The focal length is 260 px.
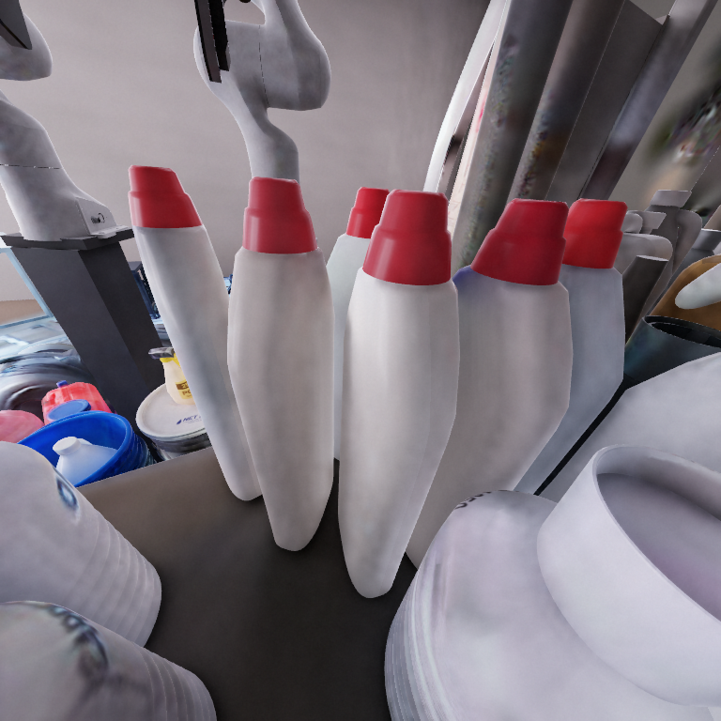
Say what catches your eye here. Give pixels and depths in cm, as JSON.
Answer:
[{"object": "white bottle", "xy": [292, 345], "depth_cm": 12.0}]

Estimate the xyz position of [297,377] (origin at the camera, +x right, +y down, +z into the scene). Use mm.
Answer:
(-32, 9, 129)

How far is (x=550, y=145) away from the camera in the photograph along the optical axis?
10.51 inches

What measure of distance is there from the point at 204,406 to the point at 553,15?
376 mm

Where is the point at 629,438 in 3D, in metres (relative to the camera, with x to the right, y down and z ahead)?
(0.122, 0.036, 0.117)

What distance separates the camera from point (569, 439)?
0.148 m

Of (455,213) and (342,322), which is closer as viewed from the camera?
(342,322)

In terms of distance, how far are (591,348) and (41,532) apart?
0.850 feet

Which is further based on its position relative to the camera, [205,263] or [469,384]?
[205,263]

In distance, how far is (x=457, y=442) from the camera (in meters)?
0.138

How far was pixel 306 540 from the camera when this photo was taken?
22.1cm

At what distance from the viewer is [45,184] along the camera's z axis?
0.565 m

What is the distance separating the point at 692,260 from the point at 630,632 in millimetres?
811

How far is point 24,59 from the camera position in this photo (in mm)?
469

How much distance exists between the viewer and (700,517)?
6.6 cm

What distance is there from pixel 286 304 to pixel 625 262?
472mm

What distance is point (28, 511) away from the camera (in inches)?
4.16

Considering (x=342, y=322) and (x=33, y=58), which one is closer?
(x=342, y=322)
